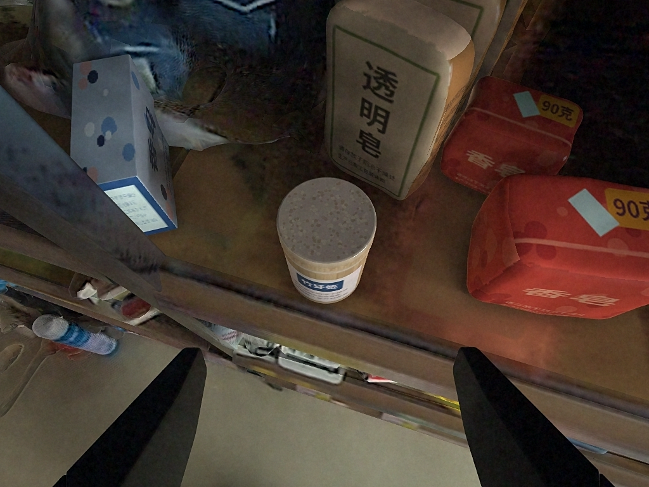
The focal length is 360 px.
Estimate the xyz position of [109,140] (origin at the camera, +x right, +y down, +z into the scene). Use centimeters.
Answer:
(-12.1, -5.8, 20.5)

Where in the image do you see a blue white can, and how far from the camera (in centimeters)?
[97,342], 114.9 centimeters

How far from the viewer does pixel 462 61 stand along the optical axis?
0.160m

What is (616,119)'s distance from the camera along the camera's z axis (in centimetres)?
21.9

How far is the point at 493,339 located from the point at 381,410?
0.292 meters

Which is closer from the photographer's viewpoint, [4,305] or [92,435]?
[4,305]

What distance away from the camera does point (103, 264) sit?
22.3 centimetres

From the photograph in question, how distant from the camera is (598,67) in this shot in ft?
0.724

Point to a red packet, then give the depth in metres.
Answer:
(494,134), 0.213 metres

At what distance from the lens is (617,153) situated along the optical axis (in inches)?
8.81

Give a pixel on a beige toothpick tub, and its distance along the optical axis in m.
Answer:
(322, 293), 0.208 m

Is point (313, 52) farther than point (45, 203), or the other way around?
point (313, 52)

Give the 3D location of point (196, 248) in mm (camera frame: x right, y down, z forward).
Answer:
(-85, 3, 244)

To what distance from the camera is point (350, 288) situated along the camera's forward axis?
0.216 metres

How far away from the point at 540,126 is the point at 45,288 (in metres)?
0.627

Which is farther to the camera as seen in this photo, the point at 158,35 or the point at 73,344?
the point at 73,344

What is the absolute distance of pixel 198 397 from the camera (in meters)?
0.091

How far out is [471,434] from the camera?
8.6cm

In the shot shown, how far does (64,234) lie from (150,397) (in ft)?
0.472

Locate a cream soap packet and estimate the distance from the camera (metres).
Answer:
(412, 51), 0.159 metres

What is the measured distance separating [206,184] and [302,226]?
0.408 feet
